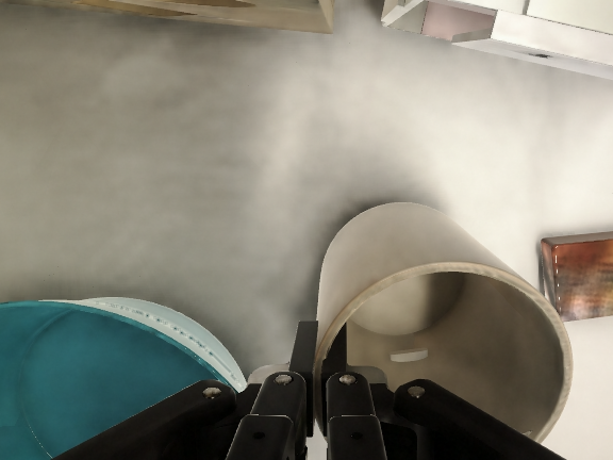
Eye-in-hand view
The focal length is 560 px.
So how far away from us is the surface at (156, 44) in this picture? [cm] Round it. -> 25
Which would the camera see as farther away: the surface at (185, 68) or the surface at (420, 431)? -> surface at (185, 68)
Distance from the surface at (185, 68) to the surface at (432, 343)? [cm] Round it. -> 17
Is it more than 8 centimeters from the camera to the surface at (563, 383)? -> yes
